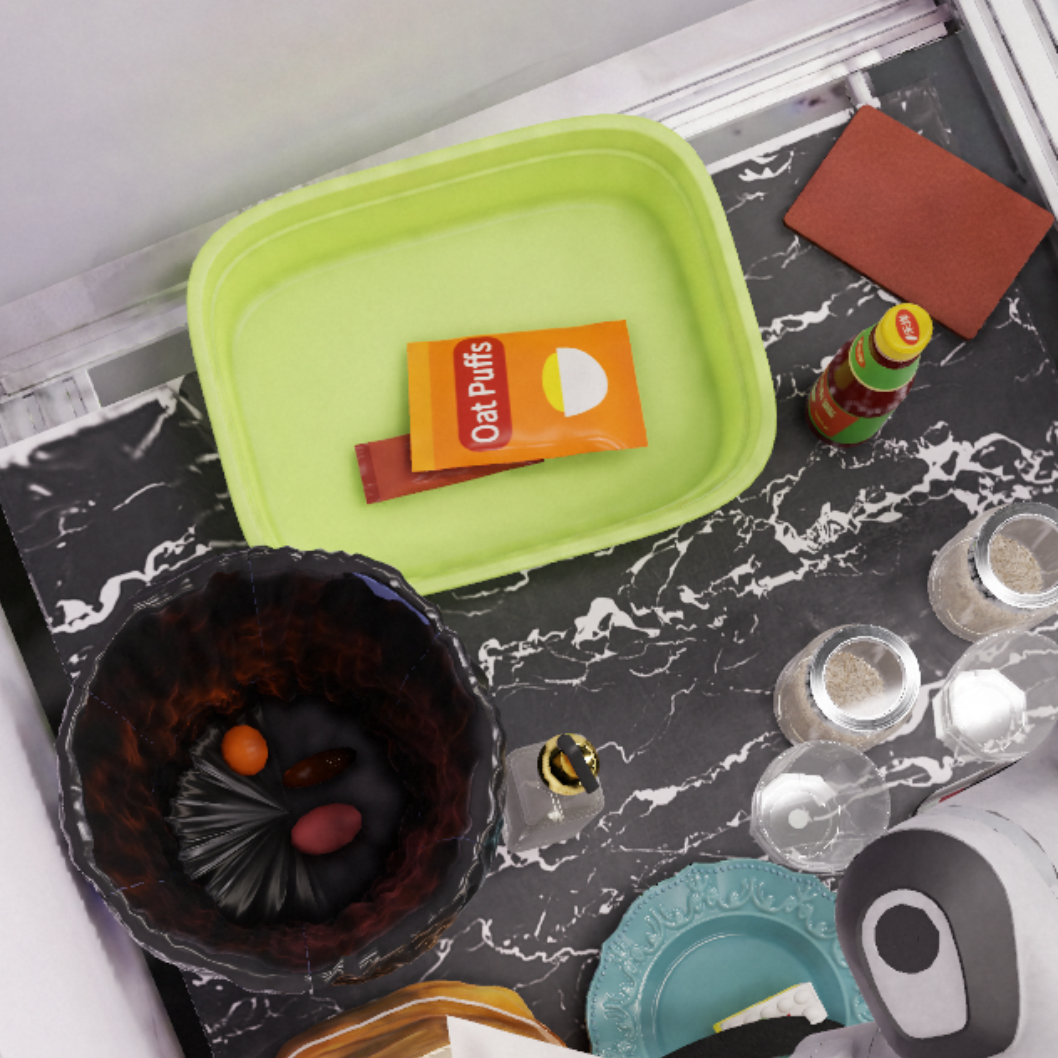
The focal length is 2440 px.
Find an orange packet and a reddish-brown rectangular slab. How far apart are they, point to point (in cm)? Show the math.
Orange packet: at (588, 394), depth ≈ 163.5 cm
Reddish-brown rectangular slab: at (970, 253), depth ≈ 165.9 cm
Gap across the image ≈ 28.1 cm
Depth gap = 165.9 − 163.5 = 2.4 cm
Distance = √(gap across the image² + depth gap²) = √(28.1² + 2.4²) = 28.2 cm
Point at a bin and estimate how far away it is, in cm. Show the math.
Location: (149, 641)
Edge pixels: (56, 770), (507, 770)
Span in pixels = 507 − 56 = 451 px
True span ≈ 25.4 cm
Depth = focal length × true span ÷ span in pixels = 2440 × 25.4 ÷ 451 = 137.4 cm
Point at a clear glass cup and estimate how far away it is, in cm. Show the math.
Location: (807, 784)
Edge pixels: (767, 855), (868, 758)
Span in pixels = √((868 − 767)² + (855 − 758)²) = 140 px
True span ≈ 8.9 cm
Depth = focal length × true span ÷ span in pixels = 2440 × 8.9 ÷ 140 = 155.1 cm
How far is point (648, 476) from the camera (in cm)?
166.3
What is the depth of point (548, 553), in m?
1.581
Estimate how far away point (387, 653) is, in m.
1.447
